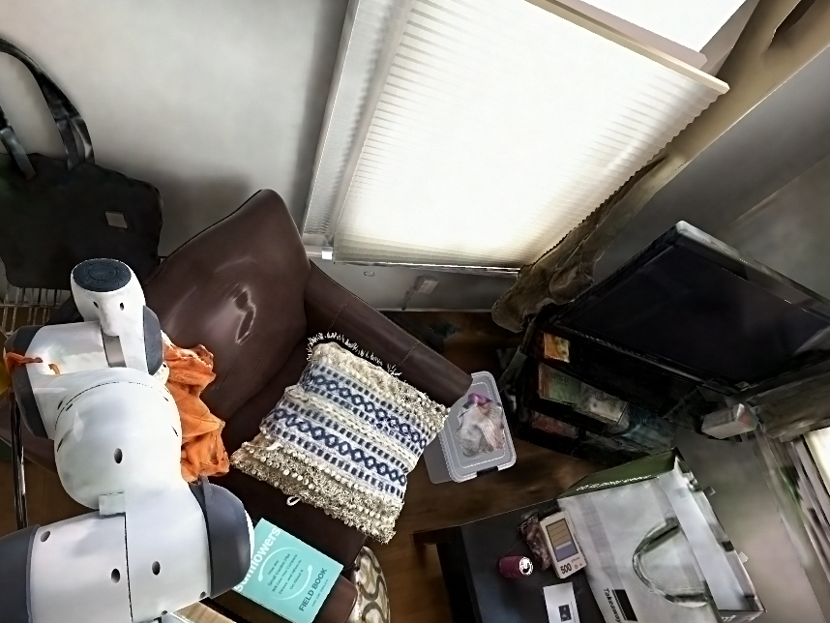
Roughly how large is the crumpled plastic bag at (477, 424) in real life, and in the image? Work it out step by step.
Real size ≈ 25.4 cm
Edges: (476, 393), (479, 452)
Size in the image = √((479 − 476)² + (452 − 393)²) = 59 px
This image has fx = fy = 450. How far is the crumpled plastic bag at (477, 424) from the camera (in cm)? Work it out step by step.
Distance = focal length × real size / size in the image = 450 × 25.4 / 59 = 193.7 cm
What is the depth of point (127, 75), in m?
1.013
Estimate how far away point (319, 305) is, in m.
1.447
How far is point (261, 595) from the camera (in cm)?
105.6
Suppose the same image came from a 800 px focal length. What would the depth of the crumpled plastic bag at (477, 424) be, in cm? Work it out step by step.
Distance = focal length × real size / size in the image = 800 × 25.4 / 59 = 344.4 cm
